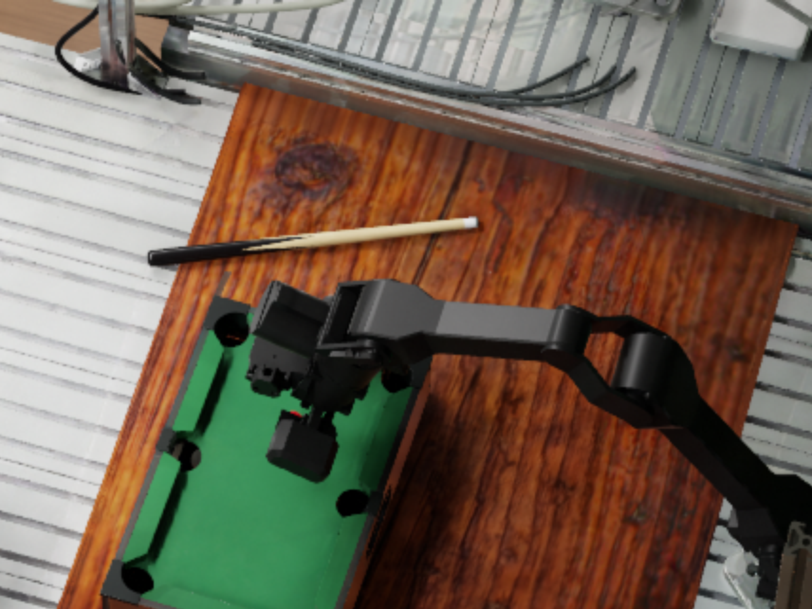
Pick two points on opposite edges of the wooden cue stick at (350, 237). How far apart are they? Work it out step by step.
Real size ≈ 34.0 cm
Opposite edges: (148, 258), (477, 225)
Size in pixels = √((477 - 148)² + (258 - 225)²) = 331 px
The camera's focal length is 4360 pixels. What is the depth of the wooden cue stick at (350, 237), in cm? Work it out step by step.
Depth = focal length × real size / size in pixels = 4360 × 34.0 / 331 = 447.9 cm
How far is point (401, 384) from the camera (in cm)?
437.1
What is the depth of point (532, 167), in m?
4.512
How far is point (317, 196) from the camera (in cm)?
450.8
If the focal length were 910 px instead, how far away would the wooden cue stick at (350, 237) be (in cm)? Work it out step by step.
Depth = focal length × real size / size in pixels = 910 × 34.0 / 331 = 93.5 cm
